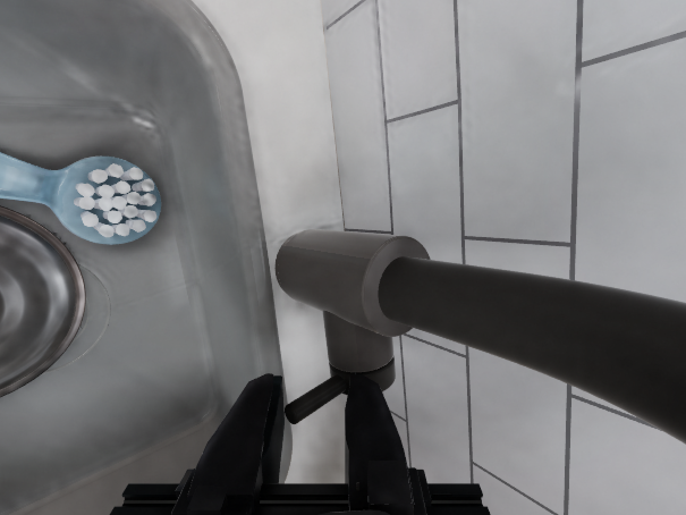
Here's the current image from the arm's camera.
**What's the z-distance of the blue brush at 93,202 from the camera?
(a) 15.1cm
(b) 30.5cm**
(a)

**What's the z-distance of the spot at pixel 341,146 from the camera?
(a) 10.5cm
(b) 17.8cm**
(b)

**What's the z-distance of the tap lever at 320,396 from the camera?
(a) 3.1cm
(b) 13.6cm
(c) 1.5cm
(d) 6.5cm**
(b)

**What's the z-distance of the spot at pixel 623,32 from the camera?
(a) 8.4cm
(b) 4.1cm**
(a)

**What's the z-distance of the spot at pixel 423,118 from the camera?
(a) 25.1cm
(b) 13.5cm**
(b)

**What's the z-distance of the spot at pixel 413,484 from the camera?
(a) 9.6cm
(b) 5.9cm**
(a)

